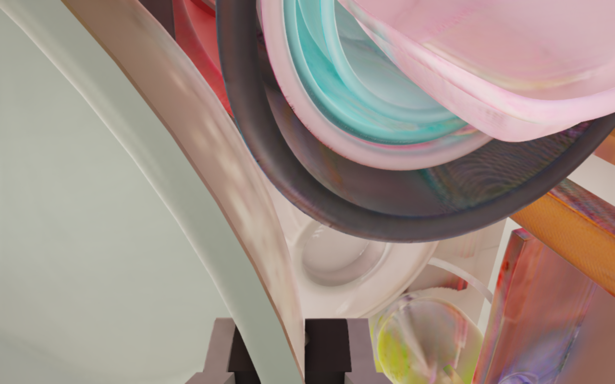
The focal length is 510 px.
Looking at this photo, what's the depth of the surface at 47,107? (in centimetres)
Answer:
14.6 centimetres
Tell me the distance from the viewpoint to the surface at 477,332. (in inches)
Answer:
48.4 inches
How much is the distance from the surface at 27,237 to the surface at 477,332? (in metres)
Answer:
1.211 metres
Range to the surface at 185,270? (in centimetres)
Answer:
16.0 centimetres
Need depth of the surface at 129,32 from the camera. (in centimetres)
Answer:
7.9 centimetres
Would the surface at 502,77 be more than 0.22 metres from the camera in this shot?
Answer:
yes
